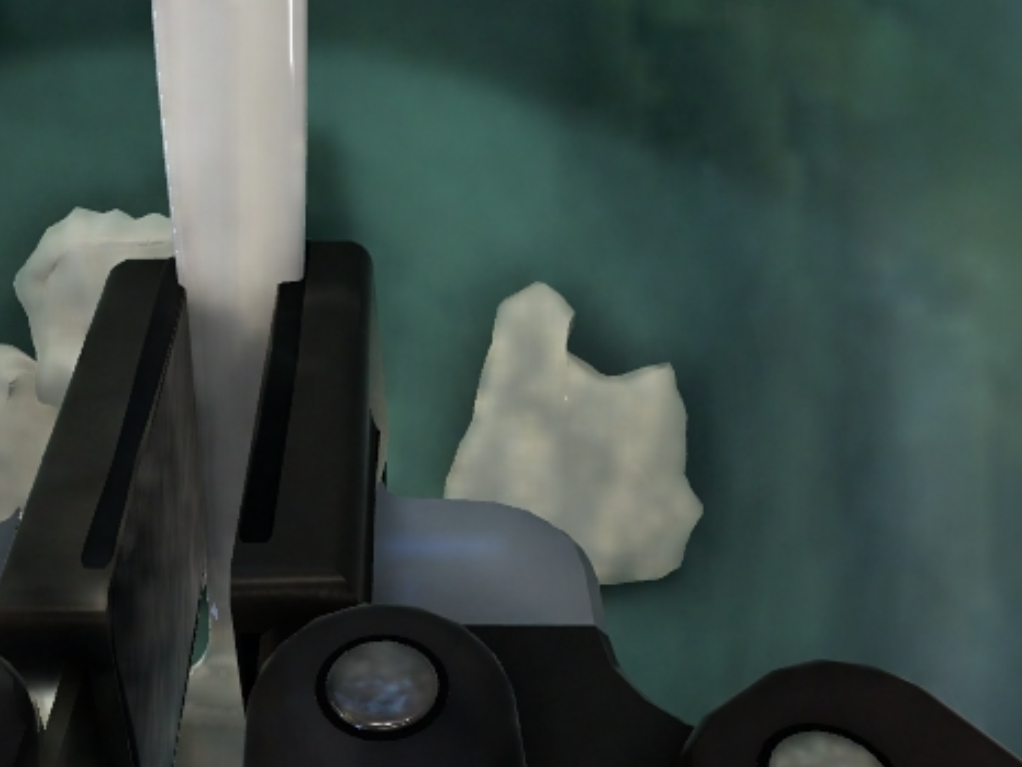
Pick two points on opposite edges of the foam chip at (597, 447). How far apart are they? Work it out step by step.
Physical size ≈ 2.7 cm
Endpoints: (479, 382), (703, 506)
Size in pixels = √((703 - 479)² + (506 - 382)²) = 256 px
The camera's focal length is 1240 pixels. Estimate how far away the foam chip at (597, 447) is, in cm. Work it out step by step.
Distance from the camera = focal length × physical size / size in pixels = 1240 × 2.7 / 256 = 13.1 cm
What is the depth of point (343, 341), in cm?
8.0
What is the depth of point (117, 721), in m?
0.065
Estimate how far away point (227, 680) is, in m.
0.107
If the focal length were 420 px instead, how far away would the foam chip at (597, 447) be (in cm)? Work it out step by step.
Distance from the camera = focal length × physical size / size in pixels = 420 × 2.7 / 256 = 4.4 cm
